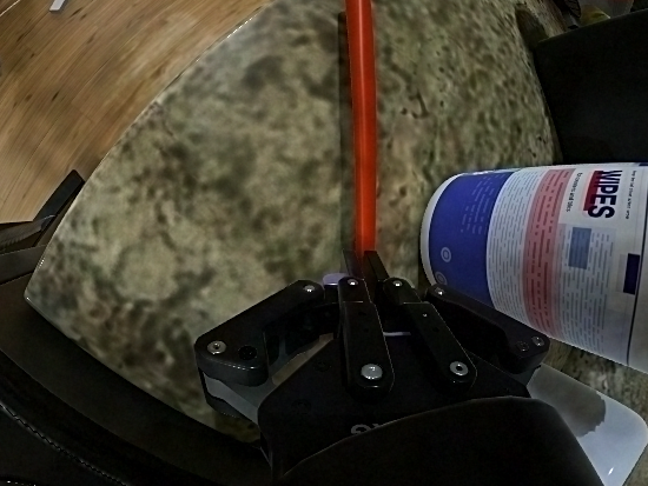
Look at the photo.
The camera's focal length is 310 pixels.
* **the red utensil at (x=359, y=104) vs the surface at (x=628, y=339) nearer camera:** The surface at (x=628, y=339)
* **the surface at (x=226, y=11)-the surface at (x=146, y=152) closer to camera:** The surface at (x=146, y=152)
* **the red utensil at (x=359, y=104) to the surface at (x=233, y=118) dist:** 0.075 meters
